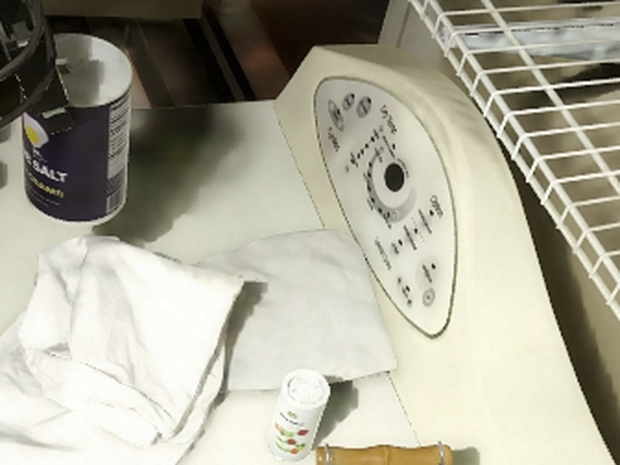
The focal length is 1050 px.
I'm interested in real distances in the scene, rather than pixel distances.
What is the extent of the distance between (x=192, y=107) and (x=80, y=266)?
0.323 metres

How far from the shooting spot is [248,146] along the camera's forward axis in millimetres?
1208

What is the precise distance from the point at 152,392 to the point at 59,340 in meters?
0.107

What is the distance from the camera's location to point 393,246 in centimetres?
105.2

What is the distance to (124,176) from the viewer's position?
920 millimetres

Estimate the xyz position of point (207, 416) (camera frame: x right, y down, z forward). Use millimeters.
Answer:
(-92, 165, 944)

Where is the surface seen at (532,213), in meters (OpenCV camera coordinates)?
(0.294, -0.026, 1.386)

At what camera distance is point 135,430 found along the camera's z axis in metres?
0.881

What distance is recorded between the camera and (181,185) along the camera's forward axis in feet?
3.763

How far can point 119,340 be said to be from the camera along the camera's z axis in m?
0.899

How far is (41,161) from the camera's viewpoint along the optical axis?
2.862ft

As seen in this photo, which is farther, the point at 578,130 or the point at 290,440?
the point at 290,440

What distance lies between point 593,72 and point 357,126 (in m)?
0.307

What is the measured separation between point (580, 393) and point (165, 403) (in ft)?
1.234

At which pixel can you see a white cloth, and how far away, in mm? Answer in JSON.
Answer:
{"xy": [89, 344], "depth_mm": 882}

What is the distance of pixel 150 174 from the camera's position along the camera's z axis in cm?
114.9

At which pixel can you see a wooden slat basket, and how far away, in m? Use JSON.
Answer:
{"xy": [336, 456], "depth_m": 0.789}
